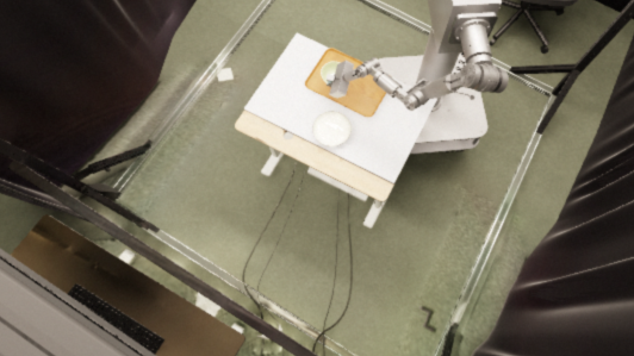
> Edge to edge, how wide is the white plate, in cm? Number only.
18
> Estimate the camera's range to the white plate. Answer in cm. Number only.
209
